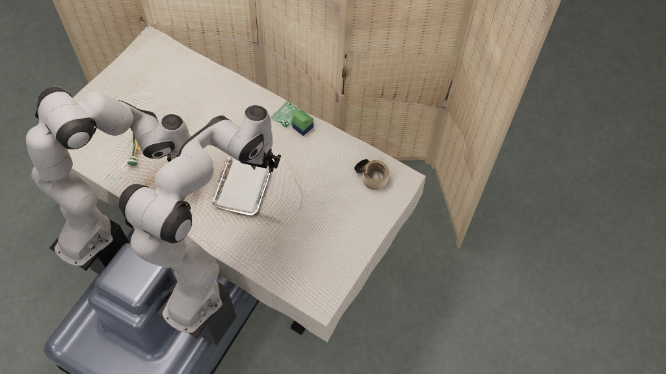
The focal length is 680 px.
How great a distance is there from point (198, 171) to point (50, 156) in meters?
0.513

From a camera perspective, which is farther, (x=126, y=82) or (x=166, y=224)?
(x=126, y=82)

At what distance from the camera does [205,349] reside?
2737 mm

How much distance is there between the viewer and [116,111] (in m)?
2.123

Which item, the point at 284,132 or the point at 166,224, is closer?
the point at 166,224

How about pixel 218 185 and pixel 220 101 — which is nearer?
pixel 218 185

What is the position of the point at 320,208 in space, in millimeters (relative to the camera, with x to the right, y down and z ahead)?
(-47, 85, 2666)

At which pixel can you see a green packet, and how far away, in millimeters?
[287, 115], 2872 millimeters

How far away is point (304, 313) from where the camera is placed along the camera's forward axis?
245.9 cm

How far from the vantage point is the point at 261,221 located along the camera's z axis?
8.634ft

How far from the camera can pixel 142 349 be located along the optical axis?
8.904ft

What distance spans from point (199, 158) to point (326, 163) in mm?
904

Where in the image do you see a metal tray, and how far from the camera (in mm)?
(261,193), 2675 mm

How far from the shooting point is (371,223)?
2.639m

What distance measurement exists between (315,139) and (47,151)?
1106 mm

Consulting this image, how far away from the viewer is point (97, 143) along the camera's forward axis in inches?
109.72

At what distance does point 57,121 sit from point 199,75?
3.414 feet

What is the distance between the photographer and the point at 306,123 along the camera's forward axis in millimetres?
2773

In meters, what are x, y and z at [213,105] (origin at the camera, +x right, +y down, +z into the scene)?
(-0.510, -0.347, 2.896)
